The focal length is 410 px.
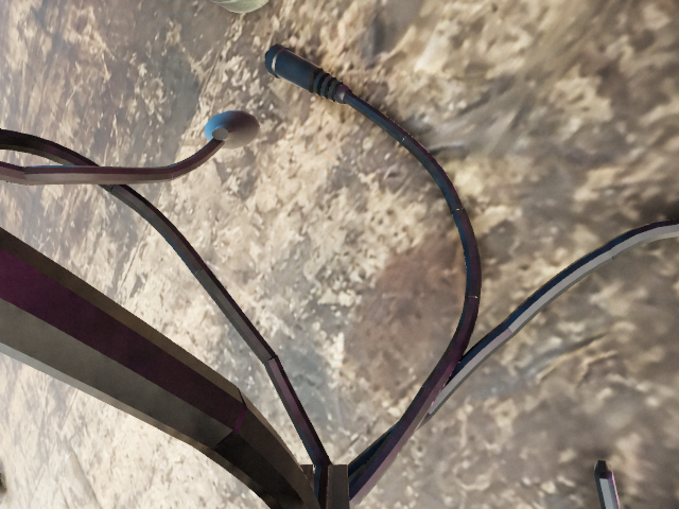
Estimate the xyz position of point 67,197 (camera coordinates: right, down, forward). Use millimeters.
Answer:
(-353, -74, 535)

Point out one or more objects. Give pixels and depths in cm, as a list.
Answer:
- black cable (141, 373): 3.9 cm

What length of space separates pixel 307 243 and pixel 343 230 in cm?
3.4

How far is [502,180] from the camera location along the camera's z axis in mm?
228

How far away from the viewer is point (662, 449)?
0.640 ft

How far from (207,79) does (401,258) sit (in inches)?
9.50

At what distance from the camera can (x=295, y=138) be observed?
31.0 cm

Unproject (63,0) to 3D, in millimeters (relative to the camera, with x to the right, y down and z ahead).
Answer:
(-339, -311, 505)

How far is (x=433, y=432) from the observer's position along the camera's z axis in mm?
262

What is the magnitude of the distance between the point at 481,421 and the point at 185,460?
1.053 feet

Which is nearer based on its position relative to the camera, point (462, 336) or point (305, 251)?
point (462, 336)

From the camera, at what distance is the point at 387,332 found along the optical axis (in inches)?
10.86

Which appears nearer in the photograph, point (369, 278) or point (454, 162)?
point (454, 162)

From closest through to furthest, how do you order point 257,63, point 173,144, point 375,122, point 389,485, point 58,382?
point 375,122
point 389,485
point 257,63
point 173,144
point 58,382

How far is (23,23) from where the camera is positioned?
1.891 feet

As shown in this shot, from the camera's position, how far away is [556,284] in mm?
187

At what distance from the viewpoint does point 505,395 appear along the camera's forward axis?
0.770 feet

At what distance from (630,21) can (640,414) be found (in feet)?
0.608
